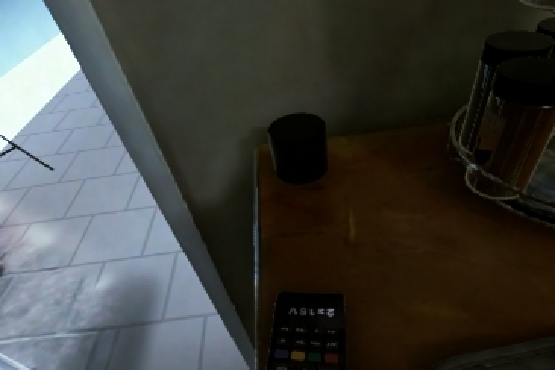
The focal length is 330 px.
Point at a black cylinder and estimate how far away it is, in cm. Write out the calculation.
Location: (293, 135)
Edge pixels: (294, 114), (305, 183)
Apparent size = √((305 - 294)² + (183 - 114)²) = 70 px
Real size ≈ 6.8 cm
Distance from the camera = focal length × real size / apparent size = 330 × 6.8 / 70 = 32.1 cm
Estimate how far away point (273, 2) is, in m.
0.30
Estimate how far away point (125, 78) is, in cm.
33.8
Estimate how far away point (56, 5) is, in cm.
28.9
